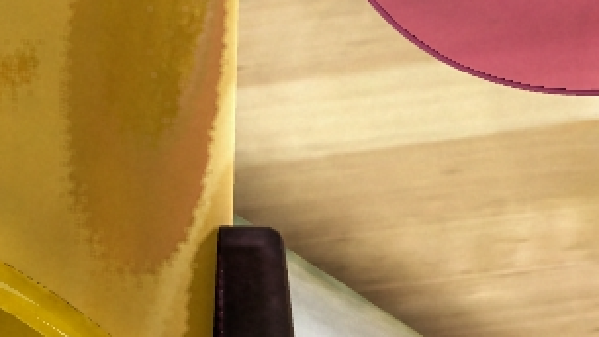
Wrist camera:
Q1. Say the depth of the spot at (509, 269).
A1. I'd estimate 342 millimetres.

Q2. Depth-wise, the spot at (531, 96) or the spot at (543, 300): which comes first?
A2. Closer: the spot at (531, 96)

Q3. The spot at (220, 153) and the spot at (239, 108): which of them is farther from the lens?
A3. The spot at (239, 108).

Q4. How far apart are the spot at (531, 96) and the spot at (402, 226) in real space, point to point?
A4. 54 millimetres

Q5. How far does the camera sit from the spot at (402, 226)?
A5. 328 millimetres.

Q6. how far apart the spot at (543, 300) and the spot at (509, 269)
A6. Best guess: 18 millimetres.

